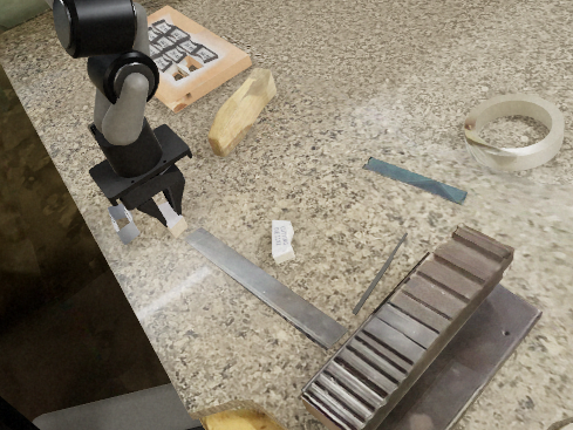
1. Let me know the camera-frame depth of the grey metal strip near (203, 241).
roughly 748 mm
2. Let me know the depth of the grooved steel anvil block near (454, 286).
roughly 551 mm
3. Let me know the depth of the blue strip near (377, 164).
roughly 765 mm
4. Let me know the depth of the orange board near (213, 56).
roughly 972 mm
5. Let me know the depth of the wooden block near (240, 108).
roughly 840 mm
